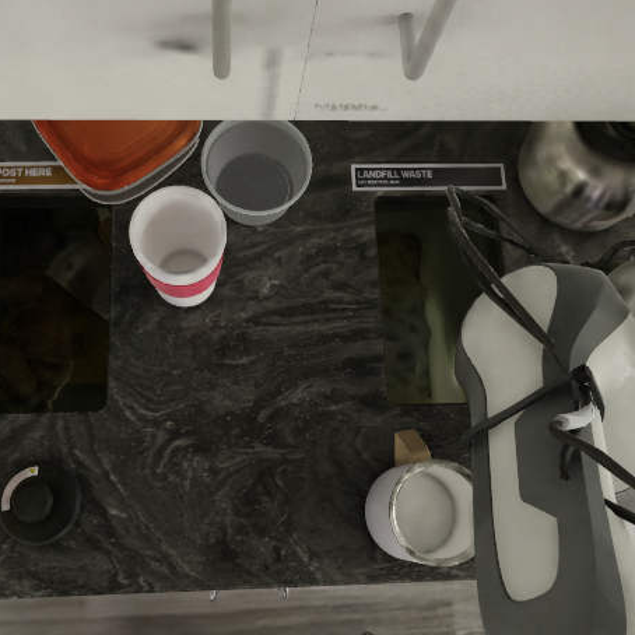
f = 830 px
Can you tell how far the silver coffee carafe seen at (628, 174) is from the camera? Give it in m. Return JSON.
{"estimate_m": 0.850}

How far does the camera sit from the plastic food container seen at (137, 188)? Give it in m. Return JSON.
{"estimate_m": 0.877}

What's the distance from my viewpoint to the black round lid seen at (48, 495)? Give it in m. Return JSON.
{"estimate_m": 0.795}

Could you tell me how far apart point (452, 269) and the white canister seen at (434, 498) really are? Give it in m. Return JSON.
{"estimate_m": 0.641}

How far off is the white canister seen at (434, 498) from whoever took this picture? Give it in m. Return JSON.
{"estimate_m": 0.851}

